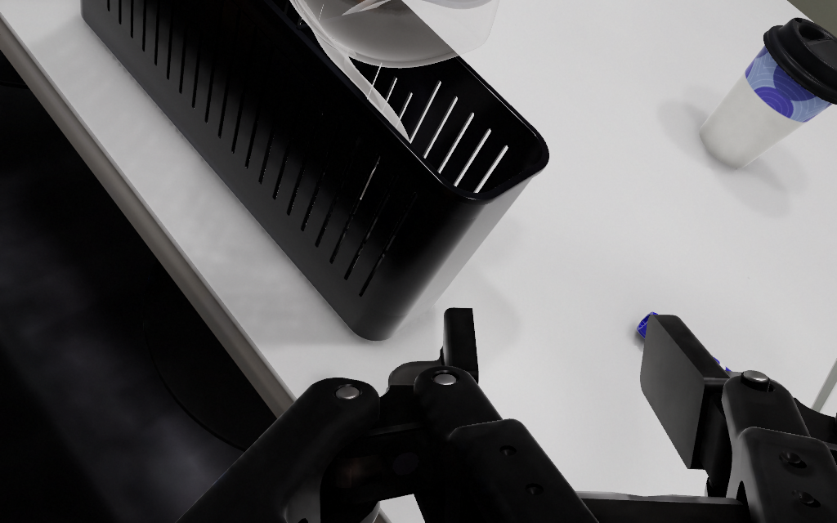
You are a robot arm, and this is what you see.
**remaining end effector advance to the black container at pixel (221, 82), in millimeters? Leave out the unit.**
133

**how much sideways and how much vertical for the gripper to target the black container
Give it in millimeters. Leave out the unit. Use signs: + is right and up.**
[-129, 59]

**How far forward along the gripper's pointing direction does the spot at pixel (642, 187) sit relative to the gripper's fingertips, in millimeters? Leave out the unit.**
311

**Which direction and how far sideways to align the fingertips with the paper coffee cup near (758, 118), in millimeters? Leave out the unit. Positive means right.**
215

**What's the planar correction from the current tool axis to the spot at pixel (282, 35), in millimeters? Leave out the unit. Count right and up as positive.**
[-91, 78]

**Do you know how far the fingertips are from the spot at pixel (803, 275), in millimeters? Leave out the unit.**
403

**Vertically, in the gripper's view, how far is the paper coffee cup near (758, 118) from the jaws' center line, in millimeters? Leave out the unit. Use signs: + is up.**
21

